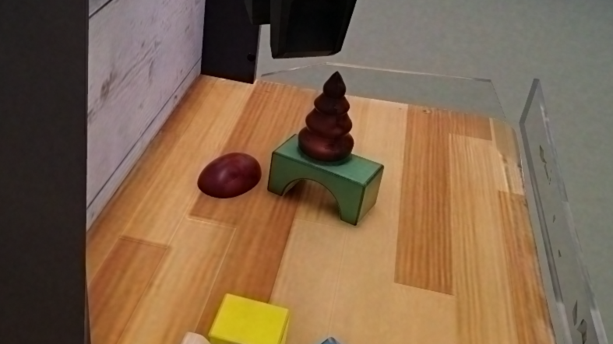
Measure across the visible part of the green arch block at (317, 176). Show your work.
Actual size: about 6.6 cm
Edges: (271, 160), (376, 198)
Size in the image = sqrt((376 - 271)^2 + (198 - 160)^2) = 112 px
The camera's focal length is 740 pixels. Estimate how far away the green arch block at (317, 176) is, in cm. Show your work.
Distance from the camera = focal length * actual size / size in the image = 740 * 6.6 / 112 = 43.6 cm
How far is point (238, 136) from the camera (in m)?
0.513
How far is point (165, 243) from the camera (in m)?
0.404
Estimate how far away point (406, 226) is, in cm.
43.4
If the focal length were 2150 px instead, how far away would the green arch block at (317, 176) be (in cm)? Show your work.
Distance from the camera = focal length * actual size / size in the image = 2150 * 6.6 / 112 = 126.7 cm
